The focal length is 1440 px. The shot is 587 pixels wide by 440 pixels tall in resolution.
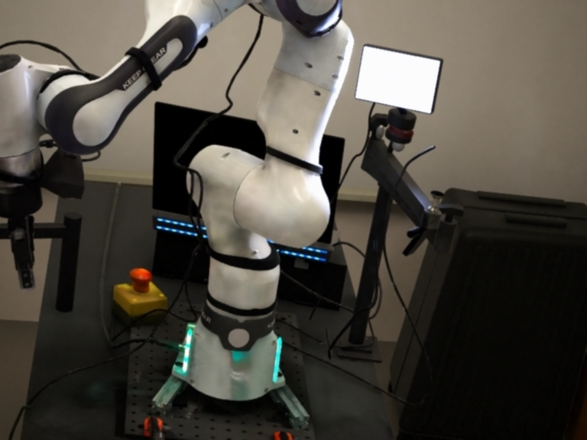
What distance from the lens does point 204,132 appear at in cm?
261.0

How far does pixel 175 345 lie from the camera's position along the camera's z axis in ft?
7.789

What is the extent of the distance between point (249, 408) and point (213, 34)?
1810 mm

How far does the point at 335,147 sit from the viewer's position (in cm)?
257.7

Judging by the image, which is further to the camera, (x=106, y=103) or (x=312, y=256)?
(x=312, y=256)

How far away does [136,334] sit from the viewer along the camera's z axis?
8.285 ft

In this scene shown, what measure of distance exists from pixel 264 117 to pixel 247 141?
41.4cm

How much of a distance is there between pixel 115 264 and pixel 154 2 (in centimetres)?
82.9

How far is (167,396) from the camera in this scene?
7.574 ft

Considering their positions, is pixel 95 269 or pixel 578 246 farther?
pixel 578 246

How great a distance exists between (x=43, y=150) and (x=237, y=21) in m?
0.656

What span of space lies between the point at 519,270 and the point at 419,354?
350 mm

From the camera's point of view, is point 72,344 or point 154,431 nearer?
point 154,431

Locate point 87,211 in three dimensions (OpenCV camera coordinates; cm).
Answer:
(-43.0, -1.7, 298.9)

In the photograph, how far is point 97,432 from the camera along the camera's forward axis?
2.240 metres

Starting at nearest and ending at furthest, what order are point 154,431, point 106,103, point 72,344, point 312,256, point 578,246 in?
point 106,103 < point 154,431 < point 72,344 < point 312,256 < point 578,246

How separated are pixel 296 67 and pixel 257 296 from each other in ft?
1.200

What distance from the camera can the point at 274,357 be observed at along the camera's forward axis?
2.348 meters

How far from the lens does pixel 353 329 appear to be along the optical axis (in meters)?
2.591

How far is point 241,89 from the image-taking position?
4.047m

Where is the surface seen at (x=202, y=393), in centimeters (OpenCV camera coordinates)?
(-15.0, 28.6, 235.7)

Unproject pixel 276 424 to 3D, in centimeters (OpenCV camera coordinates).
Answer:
(-2.8, 33.1, 232.8)

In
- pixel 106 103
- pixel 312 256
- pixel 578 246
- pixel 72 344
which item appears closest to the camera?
pixel 106 103
